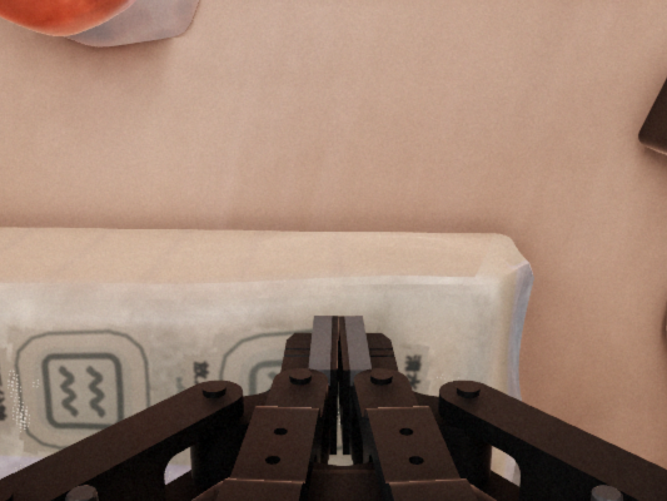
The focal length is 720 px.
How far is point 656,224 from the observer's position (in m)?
0.28

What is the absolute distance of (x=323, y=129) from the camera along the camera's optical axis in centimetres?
26.5

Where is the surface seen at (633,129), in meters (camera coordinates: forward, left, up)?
(0.265, -0.110, 0.044)

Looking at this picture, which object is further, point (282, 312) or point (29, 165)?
point (29, 165)

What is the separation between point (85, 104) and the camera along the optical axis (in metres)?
0.26

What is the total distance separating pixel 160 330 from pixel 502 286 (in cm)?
9.8

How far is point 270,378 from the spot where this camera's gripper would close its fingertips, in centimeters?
2.3

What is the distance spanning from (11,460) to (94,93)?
0.420ft

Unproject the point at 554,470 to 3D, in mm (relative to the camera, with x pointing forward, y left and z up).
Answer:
(130, -40, -39)

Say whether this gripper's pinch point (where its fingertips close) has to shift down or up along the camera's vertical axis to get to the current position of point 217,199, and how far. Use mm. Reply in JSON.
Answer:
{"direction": "up", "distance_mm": 48}

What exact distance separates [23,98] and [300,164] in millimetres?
103

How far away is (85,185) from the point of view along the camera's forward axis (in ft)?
0.89

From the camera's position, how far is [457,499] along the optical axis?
10.5 cm

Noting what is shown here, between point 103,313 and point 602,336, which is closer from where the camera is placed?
point 103,313

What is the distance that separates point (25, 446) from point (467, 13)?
0.20 metres

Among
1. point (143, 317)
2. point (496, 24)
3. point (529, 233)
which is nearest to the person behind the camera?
point (143, 317)

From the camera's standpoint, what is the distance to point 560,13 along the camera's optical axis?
254mm

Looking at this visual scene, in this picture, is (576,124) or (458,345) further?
(576,124)

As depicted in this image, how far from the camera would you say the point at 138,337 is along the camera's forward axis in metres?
0.20

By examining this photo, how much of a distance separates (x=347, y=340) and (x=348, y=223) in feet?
0.33

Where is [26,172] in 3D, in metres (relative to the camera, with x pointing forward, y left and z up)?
(0.269, 0.114, 0.029)

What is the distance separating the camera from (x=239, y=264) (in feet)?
0.73

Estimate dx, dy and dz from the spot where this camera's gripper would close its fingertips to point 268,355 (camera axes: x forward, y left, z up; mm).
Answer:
(7, 20, 0)

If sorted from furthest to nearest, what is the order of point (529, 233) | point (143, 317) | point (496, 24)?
point (529, 233), point (496, 24), point (143, 317)

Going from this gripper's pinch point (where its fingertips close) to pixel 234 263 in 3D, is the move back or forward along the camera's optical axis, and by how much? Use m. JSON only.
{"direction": "forward", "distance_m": 0.027}

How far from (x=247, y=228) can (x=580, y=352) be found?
0.14 meters

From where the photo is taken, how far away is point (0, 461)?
0.712 ft
